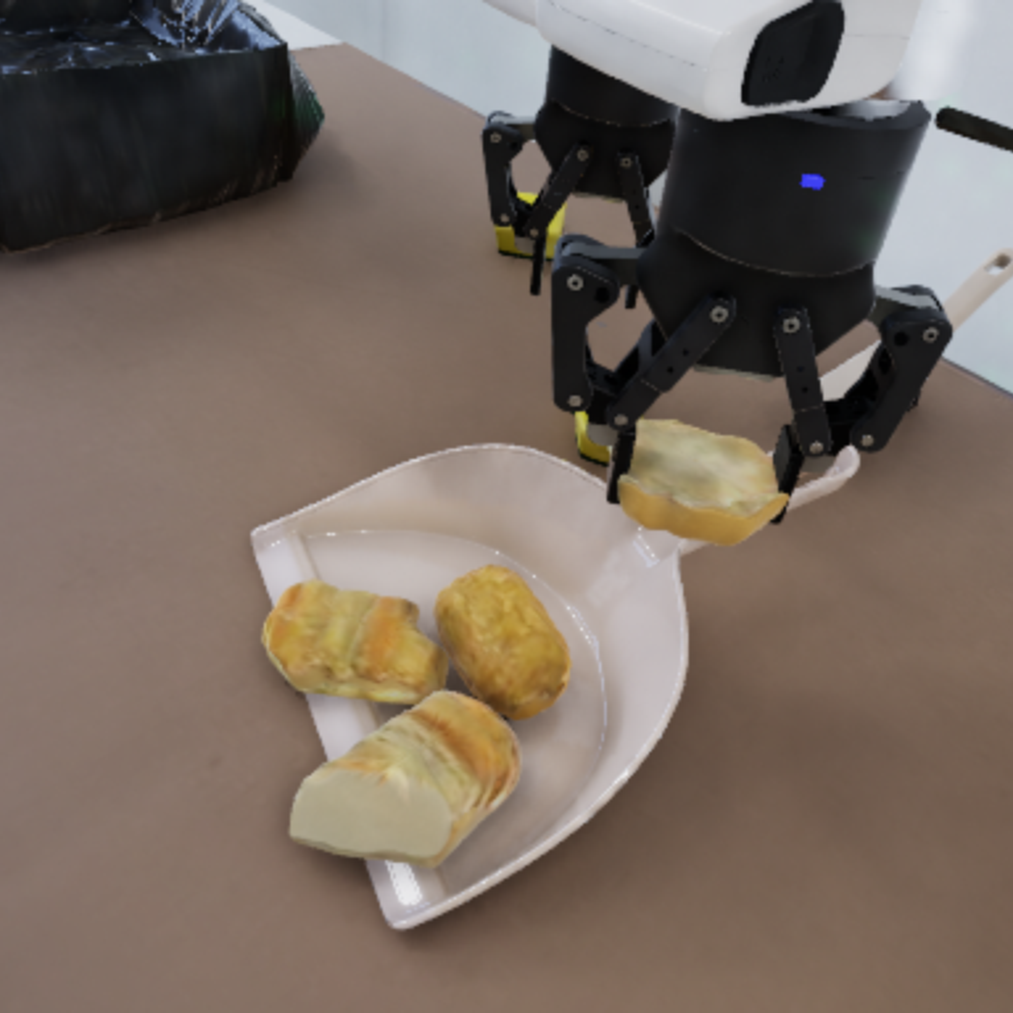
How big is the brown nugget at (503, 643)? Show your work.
True size ≈ 7.6 cm
Edge pixels: (460, 575), (545, 709)
Size in pixels = √((545 - 460)² + (709 - 575)²) = 159 px
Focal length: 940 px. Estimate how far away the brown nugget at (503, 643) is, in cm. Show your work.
Depth = focal length · true size / size in pixels = 940 · 7.6 / 159 = 44.9 cm
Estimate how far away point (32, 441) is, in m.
0.53
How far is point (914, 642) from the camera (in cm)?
51.2
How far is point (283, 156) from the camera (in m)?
0.79
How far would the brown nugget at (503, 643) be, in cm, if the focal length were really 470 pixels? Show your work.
Depth = focal length · true size / size in pixels = 470 · 7.6 / 159 = 22.5 cm
